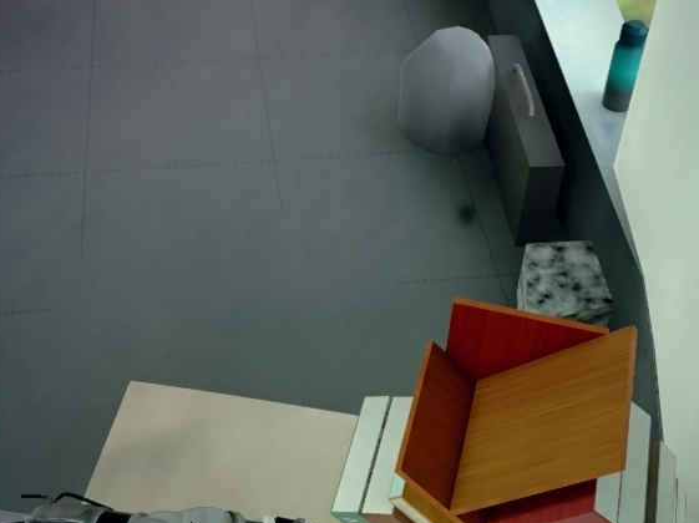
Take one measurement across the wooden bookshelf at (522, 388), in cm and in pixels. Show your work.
True span: about 19.5 cm
Edges: (504, 501), (535, 314)
Span in pixels = sqrt((535 - 504)^2 + (501 - 314)^2) = 190 px
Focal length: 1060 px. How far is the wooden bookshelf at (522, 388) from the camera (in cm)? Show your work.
Distance = focal length * true span / span in pixels = 1060 * 19.5 / 190 = 108.8 cm
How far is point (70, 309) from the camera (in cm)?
293.7
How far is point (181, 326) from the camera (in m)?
2.904
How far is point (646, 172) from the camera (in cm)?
256.6
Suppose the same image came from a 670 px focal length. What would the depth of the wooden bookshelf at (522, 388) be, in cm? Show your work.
Distance = focal length * true span / span in pixels = 670 * 19.5 / 190 = 68.8 cm
